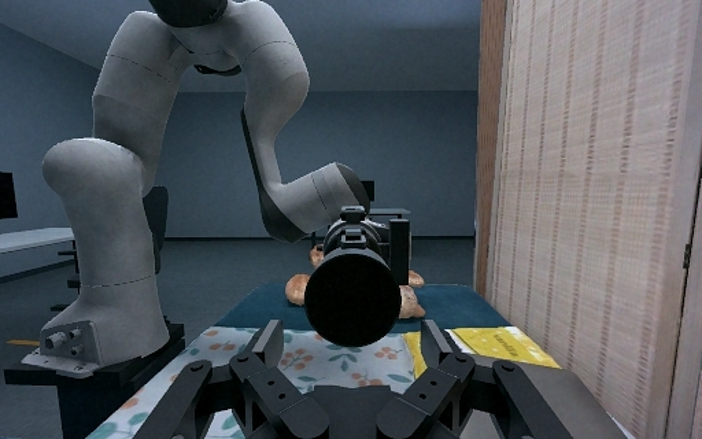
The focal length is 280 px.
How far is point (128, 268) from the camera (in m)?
0.506
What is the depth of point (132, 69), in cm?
47.7
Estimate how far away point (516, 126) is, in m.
0.787
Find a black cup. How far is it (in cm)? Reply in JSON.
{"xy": [347, 292], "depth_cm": 29.4}
